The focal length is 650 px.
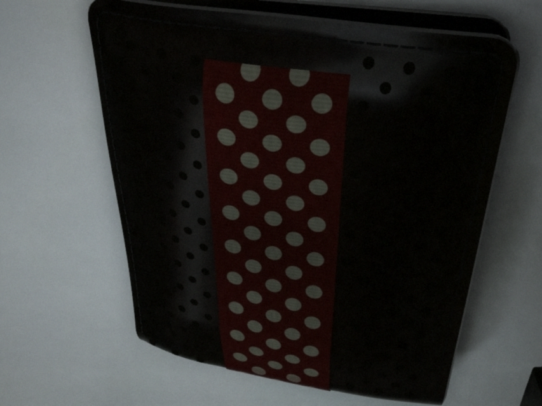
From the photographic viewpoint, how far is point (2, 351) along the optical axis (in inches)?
10.06

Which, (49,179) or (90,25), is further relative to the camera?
(49,179)

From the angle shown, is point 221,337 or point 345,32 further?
point 221,337

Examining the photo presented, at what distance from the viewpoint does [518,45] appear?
13.7 centimetres

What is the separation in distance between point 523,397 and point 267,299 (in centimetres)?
7.3

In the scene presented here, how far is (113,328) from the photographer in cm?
22.9

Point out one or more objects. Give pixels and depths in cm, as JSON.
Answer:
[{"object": "dark wallet", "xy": [267, 175], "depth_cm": 14.3}]

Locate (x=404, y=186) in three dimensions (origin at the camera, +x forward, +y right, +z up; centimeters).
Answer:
(13.7, 2.8, 0.3)

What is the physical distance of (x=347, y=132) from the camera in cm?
13.3

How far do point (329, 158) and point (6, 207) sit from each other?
0.119m

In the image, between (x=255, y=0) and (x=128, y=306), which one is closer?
(x=255, y=0)

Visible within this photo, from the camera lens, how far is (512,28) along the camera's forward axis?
0.443 ft

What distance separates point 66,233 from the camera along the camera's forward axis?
207 millimetres

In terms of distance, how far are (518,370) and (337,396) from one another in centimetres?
5.9

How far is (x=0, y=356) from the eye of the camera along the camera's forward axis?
10.16 inches

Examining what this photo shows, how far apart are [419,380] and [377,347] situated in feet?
0.057

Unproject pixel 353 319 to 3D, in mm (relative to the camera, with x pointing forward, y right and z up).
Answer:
(161, 20, -29)

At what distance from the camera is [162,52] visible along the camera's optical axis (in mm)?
137
